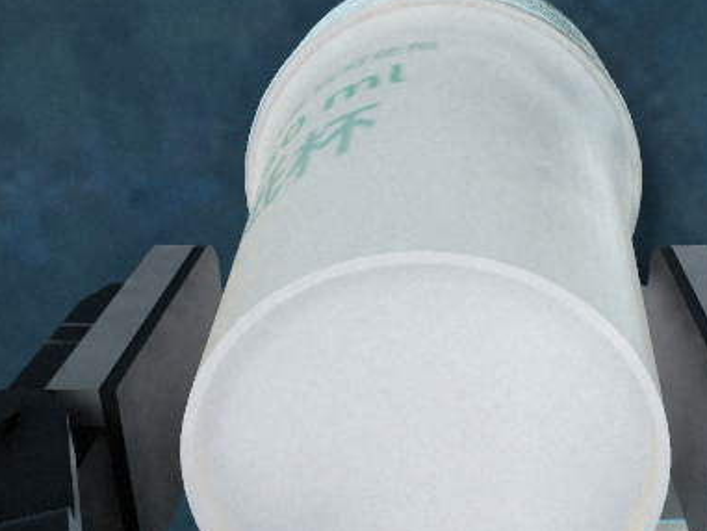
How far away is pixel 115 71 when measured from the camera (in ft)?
0.709

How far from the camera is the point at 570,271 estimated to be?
92 millimetres

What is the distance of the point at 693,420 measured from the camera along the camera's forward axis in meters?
0.097

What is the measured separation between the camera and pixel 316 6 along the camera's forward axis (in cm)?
20.5

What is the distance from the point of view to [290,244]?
9.9cm

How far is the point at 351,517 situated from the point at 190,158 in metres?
0.133

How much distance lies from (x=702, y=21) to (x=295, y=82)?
9.3cm

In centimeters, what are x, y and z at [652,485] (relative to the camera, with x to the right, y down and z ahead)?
(3.1, 2.3, 9.7)

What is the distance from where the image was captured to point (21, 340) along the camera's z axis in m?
0.248

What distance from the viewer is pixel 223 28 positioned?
20.9 centimetres

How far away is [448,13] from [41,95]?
10.6 cm

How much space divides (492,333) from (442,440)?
1.4 centimetres

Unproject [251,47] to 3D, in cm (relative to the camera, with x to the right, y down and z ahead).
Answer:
(-2.2, -4.8, 21.0)

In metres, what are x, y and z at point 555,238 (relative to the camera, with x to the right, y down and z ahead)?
(0.021, -0.003, 0.096)

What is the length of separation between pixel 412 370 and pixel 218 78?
0.435 feet

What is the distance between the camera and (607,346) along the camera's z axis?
0.309 feet

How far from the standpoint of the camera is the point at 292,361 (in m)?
0.099
